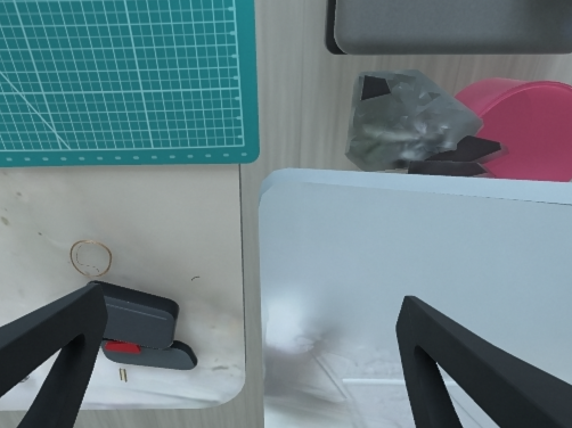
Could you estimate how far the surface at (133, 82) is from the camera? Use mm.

Depth: 198mm.

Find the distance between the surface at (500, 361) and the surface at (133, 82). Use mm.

Around 195mm, point to point.

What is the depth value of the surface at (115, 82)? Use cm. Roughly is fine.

Depth: 20cm.

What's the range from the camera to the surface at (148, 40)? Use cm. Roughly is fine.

19cm from the camera.

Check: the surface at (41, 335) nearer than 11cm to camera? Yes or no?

yes

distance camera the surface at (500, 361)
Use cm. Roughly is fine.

8cm or so.

